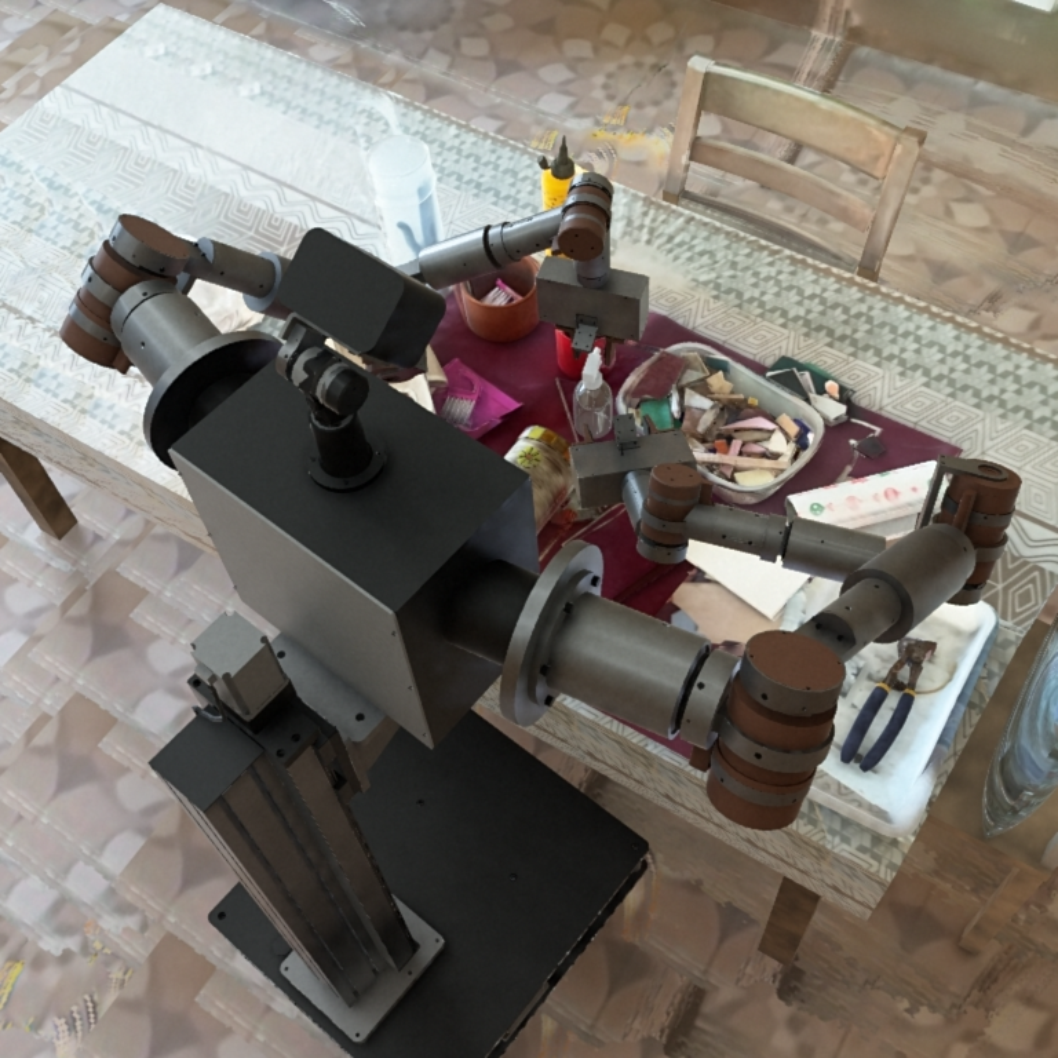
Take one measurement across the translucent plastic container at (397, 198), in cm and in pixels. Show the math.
True size ~ 9.5 cm
Opposite edges: (376, 205), (435, 188)
Size in the image = sqrt((435 - 376)**2 + (205 - 188)**2) = 61 px
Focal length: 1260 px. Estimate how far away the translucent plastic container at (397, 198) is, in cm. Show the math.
Distance = focal length * true size / size in the image = 1260 * 9.5 / 61 = 196.2 cm
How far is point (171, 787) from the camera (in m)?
1.21
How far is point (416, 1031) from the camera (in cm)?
182.4
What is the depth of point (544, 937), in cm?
188.7
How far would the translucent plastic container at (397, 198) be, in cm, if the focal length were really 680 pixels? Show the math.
Distance = focal length * true size / size in the image = 680 * 9.5 / 61 = 105.9 cm
